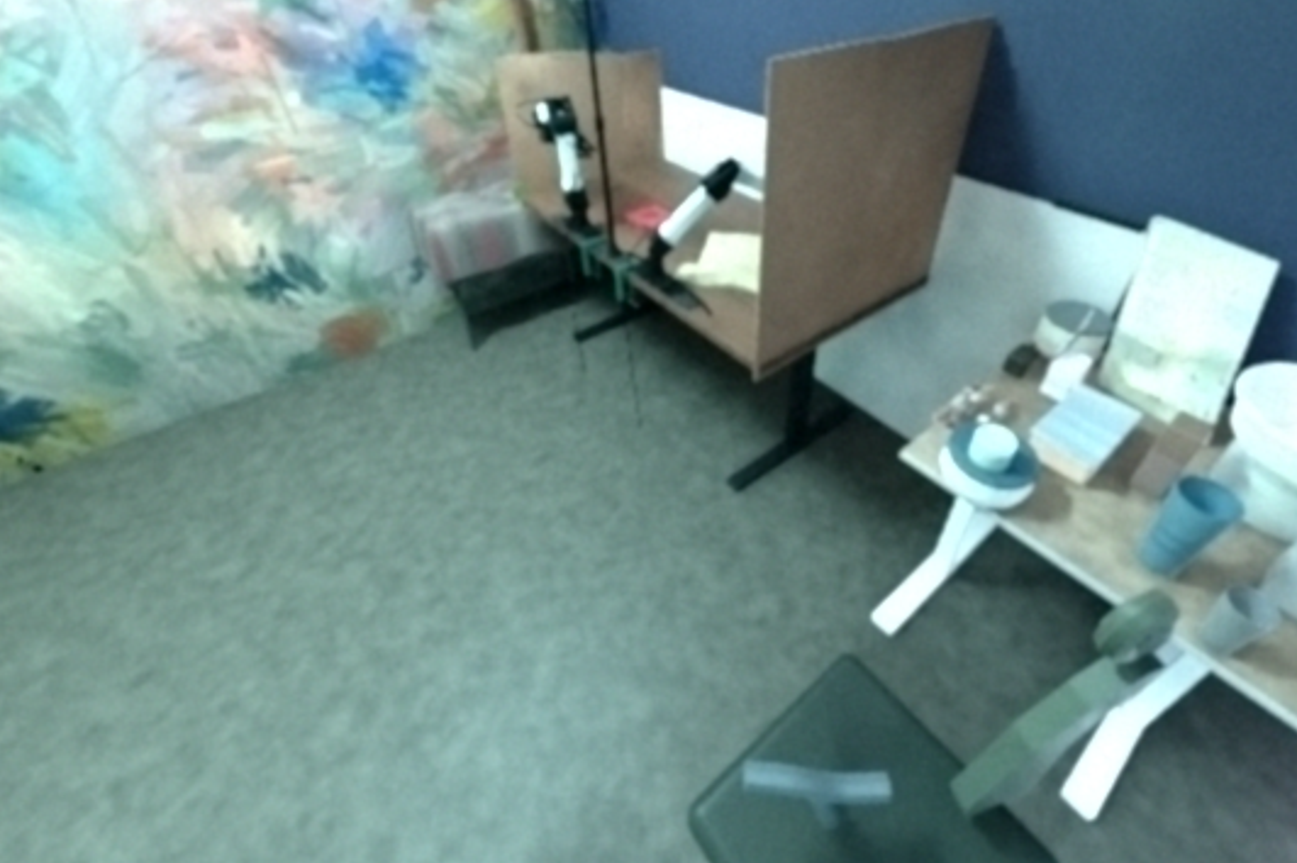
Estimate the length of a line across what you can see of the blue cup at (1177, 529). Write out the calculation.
Physical span ~ 20.0 cm
Edge pixels: (1143, 564), (1222, 485)
Span in pixels = sqrt((1222 - 1143)**2 + (564 - 485)**2) = 112 px
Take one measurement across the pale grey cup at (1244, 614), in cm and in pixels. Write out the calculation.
Physical span ~ 12.2 cm
Edge pixels: (1211, 648), (1265, 594)
Span in pixels = sqrt((1265 - 1211)**2 + (648 - 594)**2) = 76 px
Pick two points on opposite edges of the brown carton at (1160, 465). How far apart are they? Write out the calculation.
Physical span ~ 19.4 cm
Edge pixels: (1141, 492), (1197, 417)
Span in pixels = sqrt((1197 - 1141)**2 + (492 - 417)**2) = 94 px
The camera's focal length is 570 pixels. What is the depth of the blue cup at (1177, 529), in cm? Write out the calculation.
Distance = focal length * physical span / span in pixels = 570 * 20.0 / 112 = 101.8 cm
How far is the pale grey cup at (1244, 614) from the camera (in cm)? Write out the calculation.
Distance = focal length * physical span / span in pixels = 570 * 12.2 / 76 = 91.5 cm
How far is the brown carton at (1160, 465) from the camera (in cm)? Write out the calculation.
Distance = focal length * physical span / span in pixels = 570 * 19.4 / 94 = 117.6 cm
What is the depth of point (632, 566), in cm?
190.8
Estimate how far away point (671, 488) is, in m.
2.166
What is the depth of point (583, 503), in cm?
211.7
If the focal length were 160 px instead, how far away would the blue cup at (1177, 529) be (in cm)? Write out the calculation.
Distance = focal length * physical span / span in pixels = 160 * 20.0 / 112 = 28.6 cm
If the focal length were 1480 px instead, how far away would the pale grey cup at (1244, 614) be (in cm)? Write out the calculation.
Distance = focal length * physical span / span in pixels = 1480 * 12.2 / 76 = 237.6 cm
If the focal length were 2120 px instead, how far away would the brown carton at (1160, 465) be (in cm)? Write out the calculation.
Distance = focal length * physical span / span in pixels = 2120 * 19.4 / 94 = 437.5 cm
